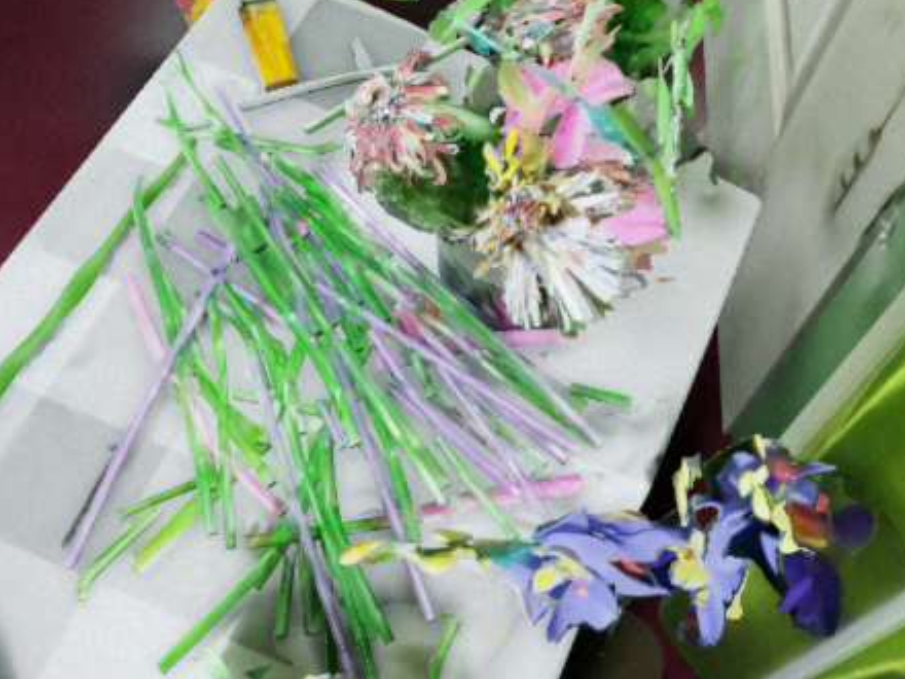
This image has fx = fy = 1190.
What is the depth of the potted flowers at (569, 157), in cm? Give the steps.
True span: about 17.4 cm
Edge pixels: (346, 162), (709, 155)
Apparent span = sqrt((709 - 346)^2 + (162 - 155)^2) = 363 px
Distance = focal length * true span / apparent span = 1190 * 17.4 / 363 = 57.0 cm
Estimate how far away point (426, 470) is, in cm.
63.2
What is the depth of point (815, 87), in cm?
78.2
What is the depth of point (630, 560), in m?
0.59
